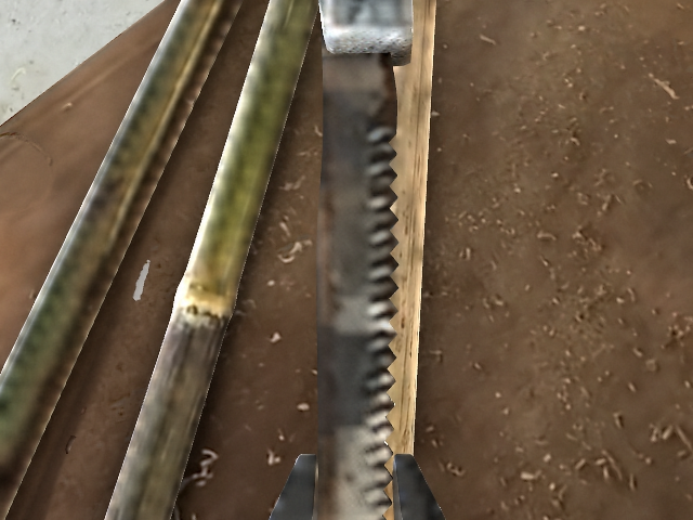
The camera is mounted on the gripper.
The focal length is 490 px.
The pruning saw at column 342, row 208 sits 11.9 cm from the camera.
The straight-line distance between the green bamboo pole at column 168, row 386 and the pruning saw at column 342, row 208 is 15.4 cm.
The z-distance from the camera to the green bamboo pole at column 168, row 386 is 22.8 cm.
